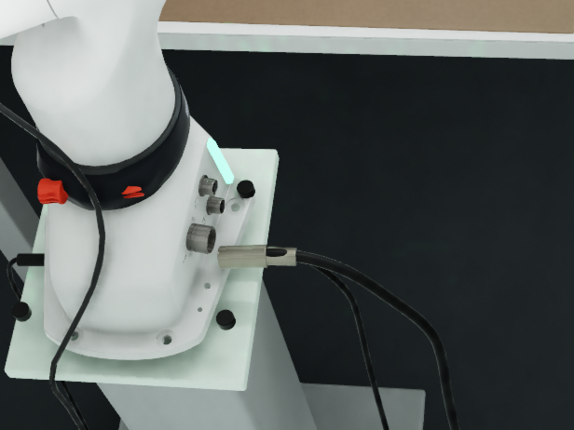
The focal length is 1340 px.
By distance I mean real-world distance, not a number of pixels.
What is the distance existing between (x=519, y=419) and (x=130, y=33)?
0.966 meters

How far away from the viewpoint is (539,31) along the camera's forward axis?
1.106 meters

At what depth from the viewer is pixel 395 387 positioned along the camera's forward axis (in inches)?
68.80

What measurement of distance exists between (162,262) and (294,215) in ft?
2.810

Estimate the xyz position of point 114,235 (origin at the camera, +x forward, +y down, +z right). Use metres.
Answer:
(1.048, 0.016, -0.136)

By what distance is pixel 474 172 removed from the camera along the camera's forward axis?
1.894 metres

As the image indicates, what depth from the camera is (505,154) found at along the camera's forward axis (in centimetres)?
190.1

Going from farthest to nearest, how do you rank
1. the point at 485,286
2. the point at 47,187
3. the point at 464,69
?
the point at 464,69
the point at 485,286
the point at 47,187

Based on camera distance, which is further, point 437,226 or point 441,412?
point 437,226

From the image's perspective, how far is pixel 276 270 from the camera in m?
1.862

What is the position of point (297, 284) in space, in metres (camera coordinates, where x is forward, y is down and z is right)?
(1.846, 0.096, 0.015)

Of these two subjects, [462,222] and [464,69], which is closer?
[462,222]

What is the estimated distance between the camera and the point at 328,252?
1.864 metres

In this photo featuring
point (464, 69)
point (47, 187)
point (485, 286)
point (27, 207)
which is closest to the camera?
point (47, 187)

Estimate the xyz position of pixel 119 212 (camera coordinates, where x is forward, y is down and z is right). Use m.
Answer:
(1.045, -0.002, -0.131)

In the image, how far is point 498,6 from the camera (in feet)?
3.690

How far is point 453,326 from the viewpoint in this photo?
1779mm

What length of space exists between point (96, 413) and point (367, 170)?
515 millimetres

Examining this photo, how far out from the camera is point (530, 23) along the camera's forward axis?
3.645 ft

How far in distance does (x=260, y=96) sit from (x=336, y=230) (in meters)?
0.267

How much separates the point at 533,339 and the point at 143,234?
84.2 centimetres

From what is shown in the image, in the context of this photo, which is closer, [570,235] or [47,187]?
[47,187]

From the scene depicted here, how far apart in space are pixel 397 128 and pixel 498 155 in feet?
0.501
